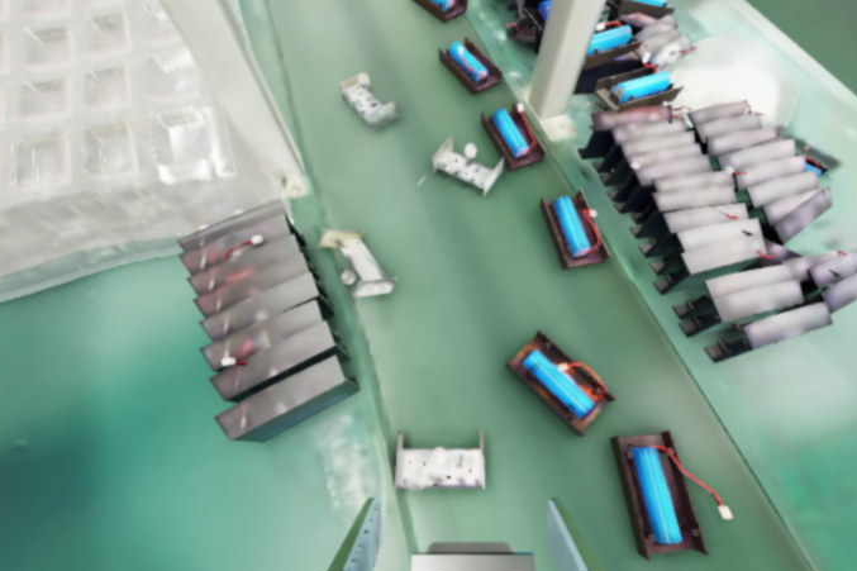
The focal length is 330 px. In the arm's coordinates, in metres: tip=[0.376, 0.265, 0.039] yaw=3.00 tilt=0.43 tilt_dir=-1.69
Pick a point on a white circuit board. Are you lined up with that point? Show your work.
White circuit board: at (436, 461)
Spot straight below the gripper: (461, 495)
Offset right in the image: about -0.019 m
Offset up in the image: about 0.028 m
Image right, in the arm's axes = (cos(yaw), sin(yaw)) = (cos(3.00), sin(3.00)) = (-0.990, 0.141)
Image up, in the arm's axes = (-sin(yaw), cos(yaw)) = (-0.141, -0.990)
Move = offset right * image right + offset up * image up = -0.019 * (-0.990, 0.141) + 0.028 * (-0.141, -0.990) = (0.015, -0.030) m
Target = tip + move = (0.376, 0.265) + (0.015, -0.030) = (0.391, 0.235) m
Distance to move = sqrt(0.015^2 + (-0.030)^2) = 0.034 m
Lined up (within 0.02 m)? 0.034 >= 0.02, so no
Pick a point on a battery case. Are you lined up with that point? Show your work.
Battery case: at (650, 503)
Spot straight below the gripper: (461, 495)
Offset right in the image: about 0.144 m
Offset up in the image: about -0.004 m
Image right, in the arm's axes = (cos(yaw), sin(yaw)) = (cos(3.00), sin(3.00)) = (-0.990, 0.141)
Image up, in the arm's axes = (-sin(yaw), cos(yaw)) = (-0.141, -0.990)
Move = offset right * image right + offset up * image up = 0.144 * (-0.990, 0.141) + (-0.004) * (-0.141, -0.990) = (-0.142, 0.024) m
Target = tip + move = (0.376, 0.265) + (-0.142, 0.024) = (0.234, 0.289) m
Distance to move = sqrt((-0.142)^2 + 0.024^2) = 0.144 m
Lined up (within 0.02 m)? 0.144 >= 0.02, so no
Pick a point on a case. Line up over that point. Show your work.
Case: at (184, 246)
Spot straight below the gripper: (461, 495)
Offset right in the image: about -0.235 m
Offset up in the image: about 0.200 m
Image right, in the arm's axes = (cos(yaw), sin(yaw)) = (cos(3.00), sin(3.00)) = (-0.990, 0.141)
Image up, in the arm's axes = (-sin(yaw), cos(yaw)) = (-0.141, -0.990)
Move = offset right * image right + offset up * image up = -0.235 * (-0.990, 0.141) + 0.200 * (-0.141, -0.990) = (0.204, -0.231) m
Target = tip + move = (0.376, 0.265) + (0.204, -0.231) = (0.580, 0.034) m
Distance to move = sqrt(0.204^2 + (-0.231)^2) = 0.308 m
Lined up before the move (within 0.02 m)? 0.308 >= 0.02, so no
